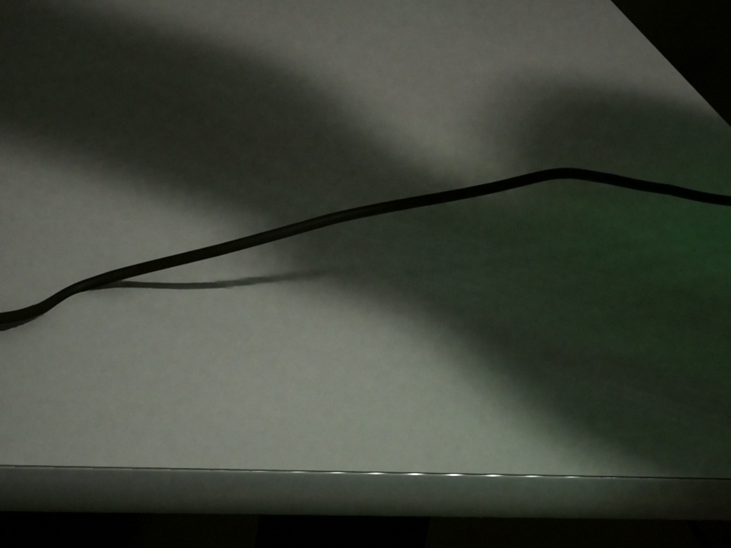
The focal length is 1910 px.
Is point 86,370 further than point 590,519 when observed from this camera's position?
No

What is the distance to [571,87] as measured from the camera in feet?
2.78

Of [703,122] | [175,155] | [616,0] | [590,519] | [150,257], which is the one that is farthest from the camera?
[590,519]

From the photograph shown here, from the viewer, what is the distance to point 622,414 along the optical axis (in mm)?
586

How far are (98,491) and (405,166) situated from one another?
25.6cm

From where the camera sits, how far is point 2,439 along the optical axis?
519mm

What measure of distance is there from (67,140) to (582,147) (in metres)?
0.21

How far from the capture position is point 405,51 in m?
0.86

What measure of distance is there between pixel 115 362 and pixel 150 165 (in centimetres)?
14.8

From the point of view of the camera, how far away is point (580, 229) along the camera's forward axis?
70.8 centimetres

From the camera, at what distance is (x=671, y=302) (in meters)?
0.66

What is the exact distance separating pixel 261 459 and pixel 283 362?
57 mm

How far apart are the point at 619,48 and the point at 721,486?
0.39 metres

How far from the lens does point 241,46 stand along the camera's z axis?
32.58 inches

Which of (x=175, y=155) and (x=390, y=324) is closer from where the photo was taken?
(x=390, y=324)

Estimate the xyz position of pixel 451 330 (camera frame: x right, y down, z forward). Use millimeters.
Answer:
(28, 18, 619)

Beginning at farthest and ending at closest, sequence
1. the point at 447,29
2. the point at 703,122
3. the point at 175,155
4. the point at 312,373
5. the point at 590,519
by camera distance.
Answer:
1. the point at 590,519
2. the point at 447,29
3. the point at 703,122
4. the point at 175,155
5. the point at 312,373

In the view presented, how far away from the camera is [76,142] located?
2.321ft

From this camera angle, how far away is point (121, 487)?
1.701 ft

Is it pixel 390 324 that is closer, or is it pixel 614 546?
pixel 390 324

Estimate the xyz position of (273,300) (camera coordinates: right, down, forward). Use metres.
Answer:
(-0.030, 0.009, 0.618)

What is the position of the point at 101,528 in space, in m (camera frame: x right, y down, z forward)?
(-0.207, 0.200, 1.500)

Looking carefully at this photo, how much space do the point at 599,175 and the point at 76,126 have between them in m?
0.20
